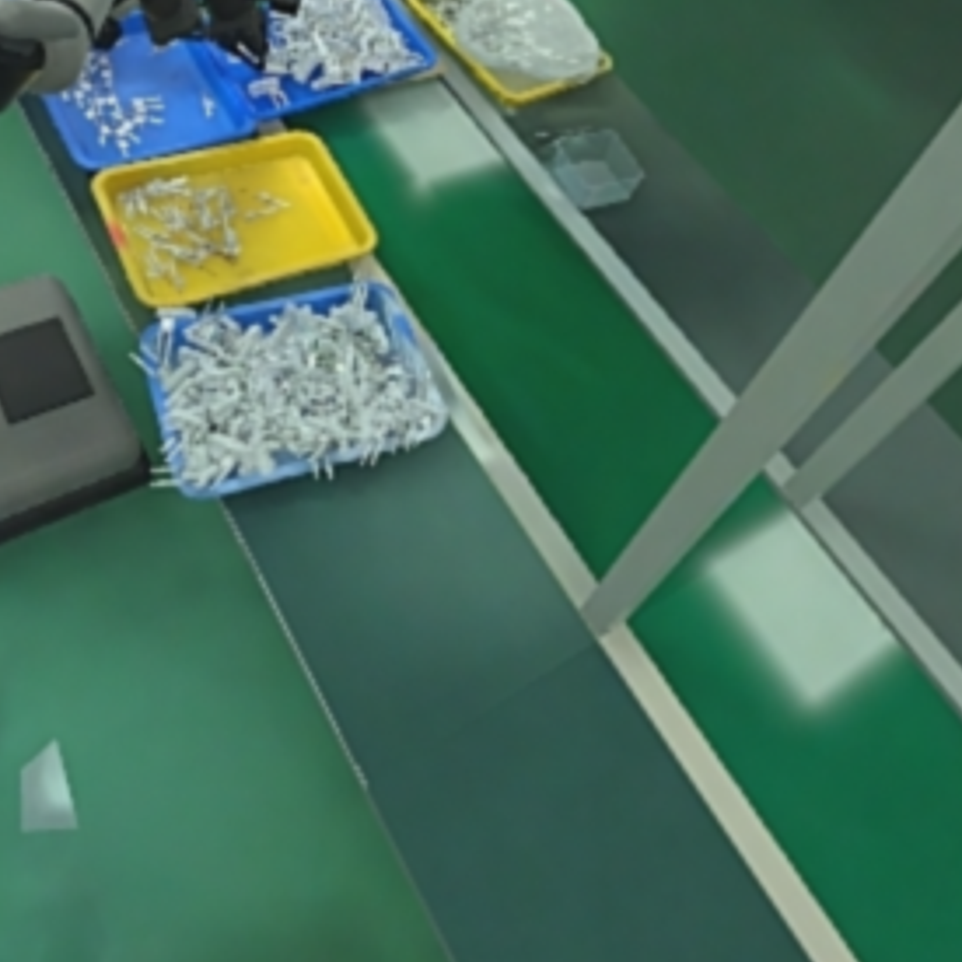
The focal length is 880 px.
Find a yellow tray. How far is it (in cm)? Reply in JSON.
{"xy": [295, 250], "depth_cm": 123.6}
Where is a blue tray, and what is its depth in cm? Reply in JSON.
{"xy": [180, 113], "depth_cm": 134.1}
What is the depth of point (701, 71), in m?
2.965
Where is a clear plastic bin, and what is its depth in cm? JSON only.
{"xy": [610, 173], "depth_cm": 146.7}
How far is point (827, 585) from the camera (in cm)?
112.2
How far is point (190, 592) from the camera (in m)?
1.664
